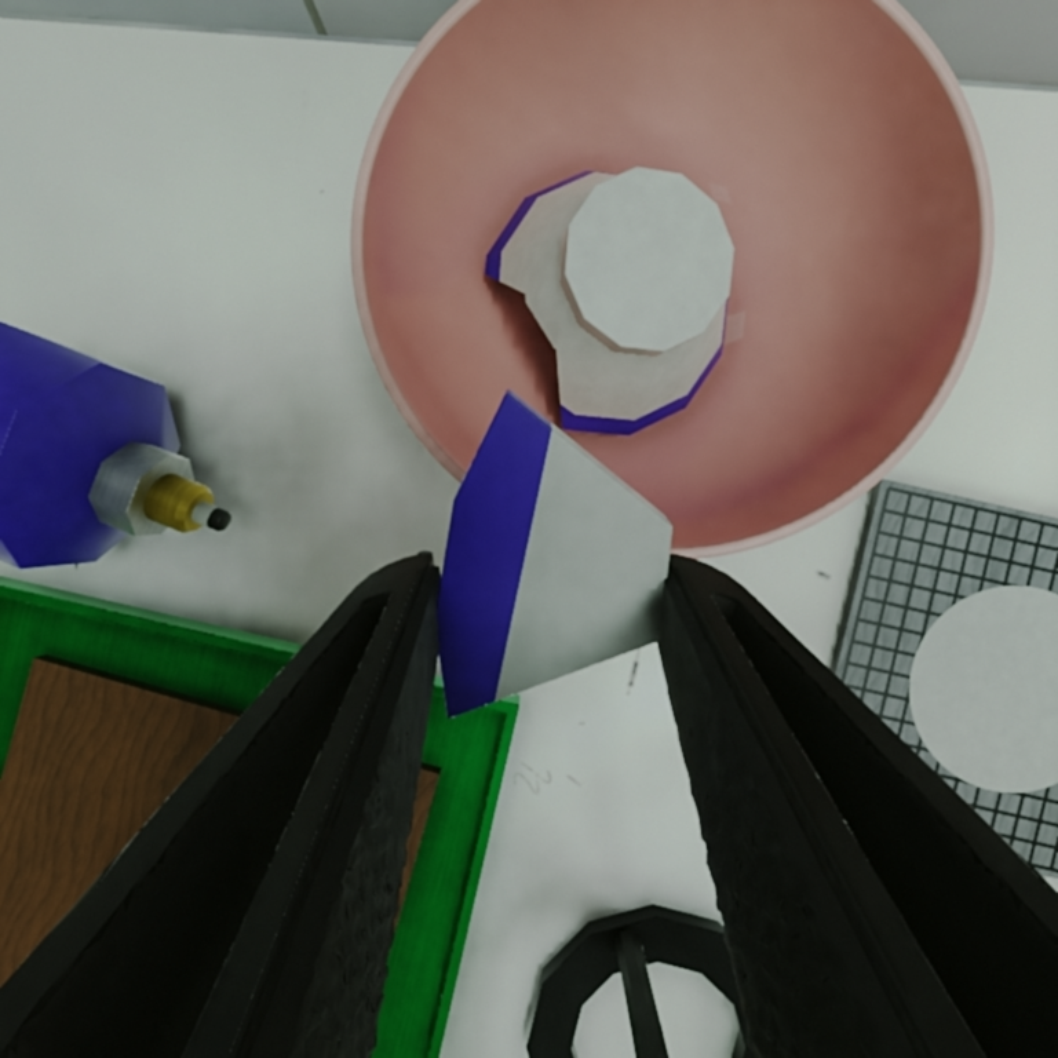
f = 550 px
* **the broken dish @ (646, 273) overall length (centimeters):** 7.7
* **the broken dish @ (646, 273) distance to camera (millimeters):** 140
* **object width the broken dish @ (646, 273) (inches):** 2.1
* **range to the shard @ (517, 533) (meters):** 0.068
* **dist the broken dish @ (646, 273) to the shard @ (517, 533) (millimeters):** 103
